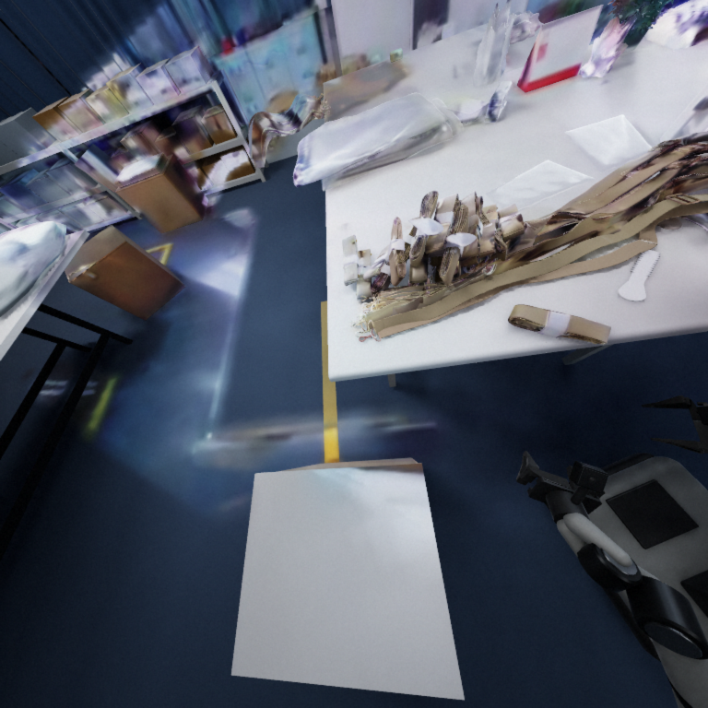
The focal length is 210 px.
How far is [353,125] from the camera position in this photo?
0.95 m

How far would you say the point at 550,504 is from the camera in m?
0.44

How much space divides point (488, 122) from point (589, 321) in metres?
1.04

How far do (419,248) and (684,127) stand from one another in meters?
0.93

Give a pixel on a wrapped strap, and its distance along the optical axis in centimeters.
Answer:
[428,203], 52.4 centimeters

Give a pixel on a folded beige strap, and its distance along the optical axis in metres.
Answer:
(557, 321), 0.477 metres

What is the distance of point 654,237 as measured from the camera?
1.787 feet

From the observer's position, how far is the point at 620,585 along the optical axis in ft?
1.09

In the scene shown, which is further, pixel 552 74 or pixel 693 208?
pixel 552 74

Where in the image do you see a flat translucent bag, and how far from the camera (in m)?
(616, 135), 0.722 m

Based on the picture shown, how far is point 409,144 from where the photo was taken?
89.7 cm

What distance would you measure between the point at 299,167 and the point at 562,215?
3.220 ft

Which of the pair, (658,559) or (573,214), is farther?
(658,559)

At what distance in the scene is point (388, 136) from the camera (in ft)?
2.91

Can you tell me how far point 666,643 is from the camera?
29.7 cm

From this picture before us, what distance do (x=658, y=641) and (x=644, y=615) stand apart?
0.122ft

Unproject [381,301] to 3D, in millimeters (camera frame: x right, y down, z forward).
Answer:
(79, -151, 602)

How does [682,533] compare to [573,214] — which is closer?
[573,214]

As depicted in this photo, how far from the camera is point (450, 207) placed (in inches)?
21.39

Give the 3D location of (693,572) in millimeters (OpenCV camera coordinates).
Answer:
(1104, 712, 677)
